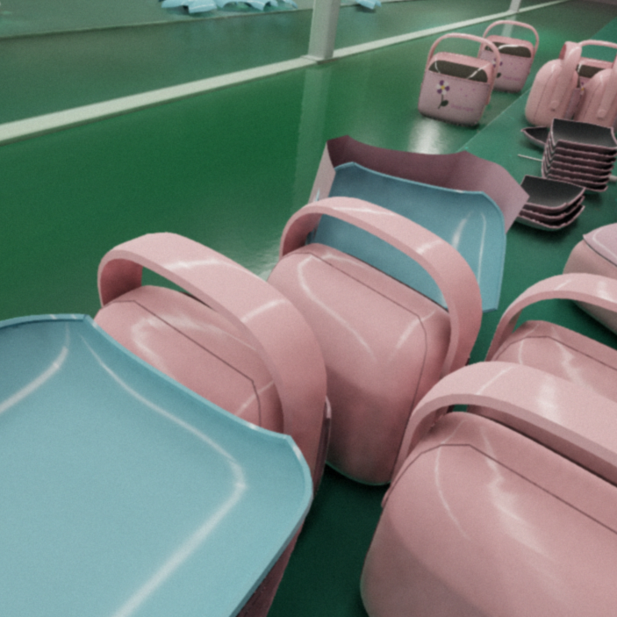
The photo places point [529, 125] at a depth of 90.5 cm.
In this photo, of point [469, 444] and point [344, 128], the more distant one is point [344, 128].
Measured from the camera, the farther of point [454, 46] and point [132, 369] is point [454, 46].
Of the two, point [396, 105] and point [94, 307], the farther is point [396, 105].
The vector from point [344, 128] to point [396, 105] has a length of 19.1 cm.
